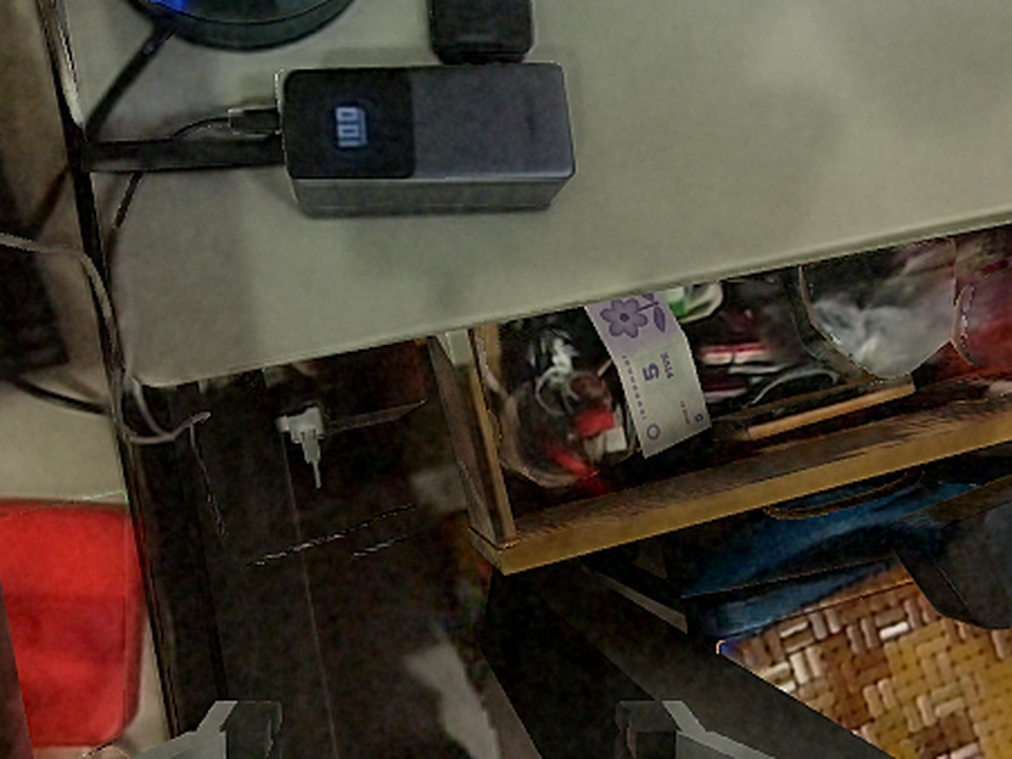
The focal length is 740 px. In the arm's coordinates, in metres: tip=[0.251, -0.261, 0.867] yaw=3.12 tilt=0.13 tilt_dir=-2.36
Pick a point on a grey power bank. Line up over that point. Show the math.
Grey power bank: pixel (334, 133)
Spot straight below the gripper: (375, 484)
Gap right in the image ≈ -0.033 m
Gap up in the image ≈ 0.202 m
Image right, in the arm's axes = (cos(yaw), sin(yaw)) = (cos(3.12), sin(3.12)) = (-1.000, 0.022)
Image up, in the arm's axes = (-sin(yaw), cos(yaw)) = (-0.022, -1.000)
Move = gap right * image right + gap up * image up = -0.033 * (-1.000, 0.022) + 0.202 * (-0.022, -1.000) = (0.029, -0.203) m
Goal = tip + move = (0.251, -0.261) + (0.029, -0.203) = (0.280, -0.464) m
Distance to move = sqrt(0.029^2 + (-0.203)^2) = 0.205 m
Lined up to begin with (within 0.02 m)? 0.205 >= 0.02, so no
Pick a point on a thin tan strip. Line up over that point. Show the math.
Thin tan strip: pixel (800, 410)
Spot straight below the gripper: (375, 484)
Gap right in the image ≈ 0.272 m
Gap up in the image ≈ 0.088 m
Image right, in the arm's axes = (cos(yaw), sin(yaw)) = (cos(3.12), sin(3.12)) = (-1.000, 0.022)
Image up, in the arm's axes = (-sin(yaw), cos(yaw)) = (-0.022, -1.000)
Move = gap right * image right + gap up * image up = 0.272 * (-1.000, 0.022) + 0.088 * (-0.022, -1.000) = (-0.274, -0.082) m
Goal = tip + move = (0.251, -0.261) + (-0.274, -0.082) = (-0.023, -0.343) m
Distance to move = sqrt((-0.274)^2 + (-0.082)^2) = 0.286 m
Lined up to begin with (within 0.02 m)? 0.286 >= 0.02, so no
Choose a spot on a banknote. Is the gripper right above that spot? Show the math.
Banknote: pixel (645, 330)
Spot straight below the gripper: (375, 484)
Gap right in the image ≈ 0.179 m
Gap up in the image ≈ 0.146 m
Image right, in the arm's axes = (cos(yaw), sin(yaw)) = (cos(3.12), sin(3.12)) = (-1.000, 0.022)
Image up, in the arm's axes = (-sin(yaw), cos(yaw)) = (-0.022, -1.000)
Move = gap right * image right + gap up * image up = 0.179 * (-1.000, 0.022) + 0.146 * (-0.022, -1.000) = (-0.182, -0.142) m
Goal = tip + move = (0.251, -0.261) + (-0.182, -0.142) = (0.069, -0.403) m
Distance to move = sqrt((-0.182)^2 + (-0.142)^2) = 0.231 m
Lined up (within 0.02 m)? 0.231 >= 0.02, so no
